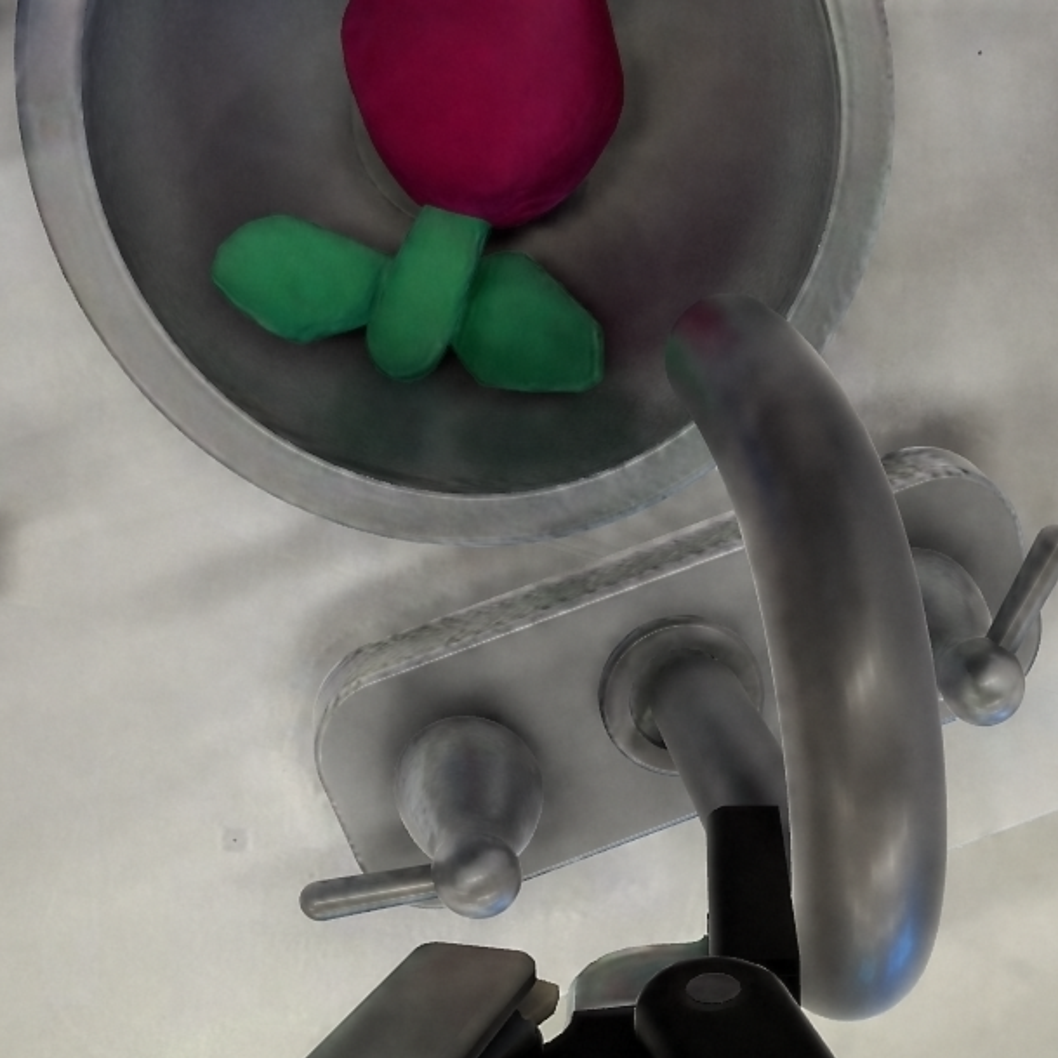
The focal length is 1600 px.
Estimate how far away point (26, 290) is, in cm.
30.1
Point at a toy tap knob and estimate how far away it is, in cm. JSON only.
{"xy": [963, 657], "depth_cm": 29.4}
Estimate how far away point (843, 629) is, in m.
0.183
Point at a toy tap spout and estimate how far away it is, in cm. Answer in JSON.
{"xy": [852, 579], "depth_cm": 18.3}
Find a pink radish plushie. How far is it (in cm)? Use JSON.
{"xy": [480, 136], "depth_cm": 31.8}
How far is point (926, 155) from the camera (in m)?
0.324
